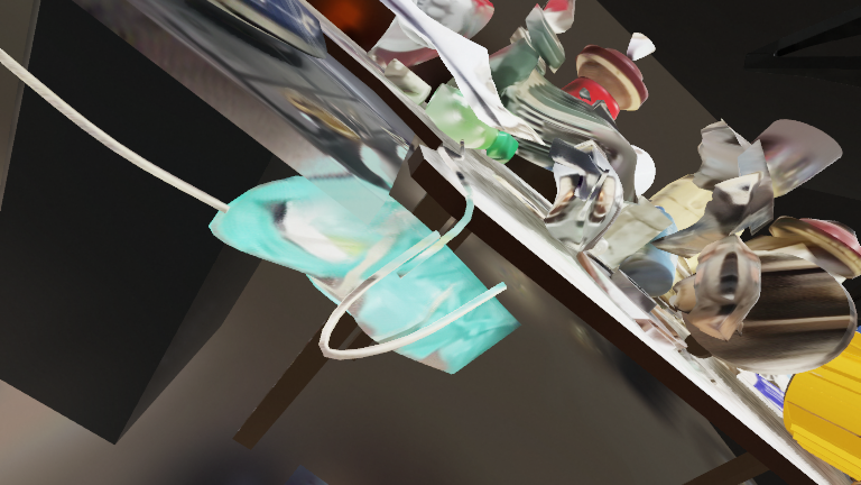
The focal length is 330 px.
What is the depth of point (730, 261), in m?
0.310
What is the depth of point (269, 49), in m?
0.300
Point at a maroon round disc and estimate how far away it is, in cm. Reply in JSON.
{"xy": [629, 82], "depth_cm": 64.8}
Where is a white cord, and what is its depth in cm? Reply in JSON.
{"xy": [388, 267], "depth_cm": 21.2}
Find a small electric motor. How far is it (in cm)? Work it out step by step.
Position in the image: (575, 227)
Endpoints: (580, 251), (588, 140)
Span in pixels = √((588 − 580)² + (251 − 140)²) = 111 px
True span ≈ 10.5 cm
Depth = focal length × true span / span in pixels = 330 × 10.5 / 111 = 31.2 cm
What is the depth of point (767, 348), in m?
0.318
